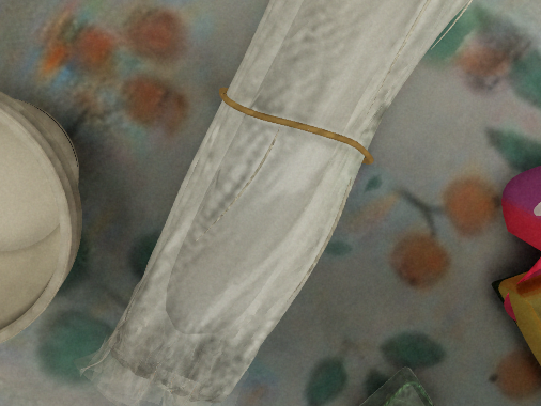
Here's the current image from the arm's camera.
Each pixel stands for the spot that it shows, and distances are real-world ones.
Point (432, 360) lies at a distance from point (305, 285) of about 2.4 inches.
Seen from the camera, point (172, 43) lies at a depth of 12.5 inches.
The depth of point (95, 401) is 13.3 inches.
The direct distance between point (444, 46) and point (95, 401) works out to 7.6 inches.
Point (444, 46) lies at roughly 12.8 inches from the camera.
